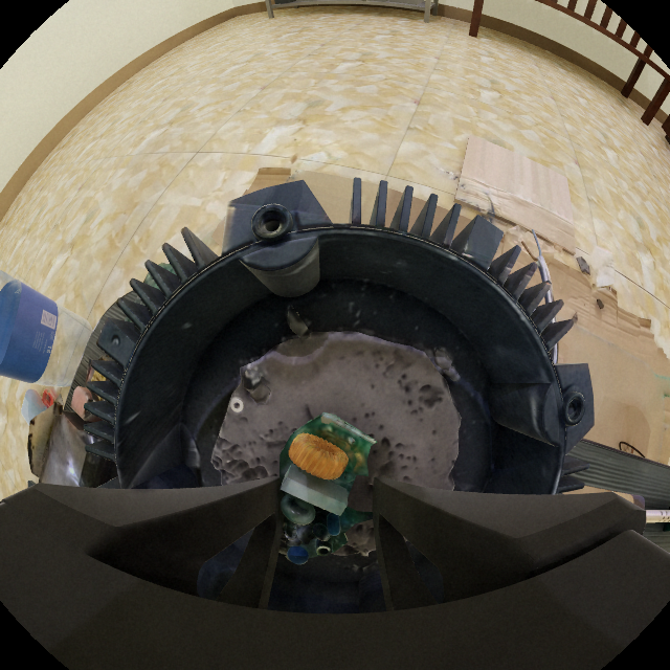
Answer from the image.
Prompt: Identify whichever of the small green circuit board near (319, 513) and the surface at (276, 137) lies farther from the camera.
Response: The surface at (276, 137), I'd say.

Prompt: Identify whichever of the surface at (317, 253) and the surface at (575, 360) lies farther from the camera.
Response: The surface at (575, 360), I'd say.

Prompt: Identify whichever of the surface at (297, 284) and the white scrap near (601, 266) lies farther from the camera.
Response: The white scrap near (601, 266), I'd say.

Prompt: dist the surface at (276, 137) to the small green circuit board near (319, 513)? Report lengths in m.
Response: I get 0.746 m.

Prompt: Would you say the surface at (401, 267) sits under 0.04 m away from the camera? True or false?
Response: False.

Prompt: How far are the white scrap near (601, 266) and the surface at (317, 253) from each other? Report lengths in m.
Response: Just about 0.677 m.

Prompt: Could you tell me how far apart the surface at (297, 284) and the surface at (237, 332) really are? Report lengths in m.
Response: Around 0.035 m.

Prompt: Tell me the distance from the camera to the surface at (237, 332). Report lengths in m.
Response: It's roughly 0.112 m from the lens.

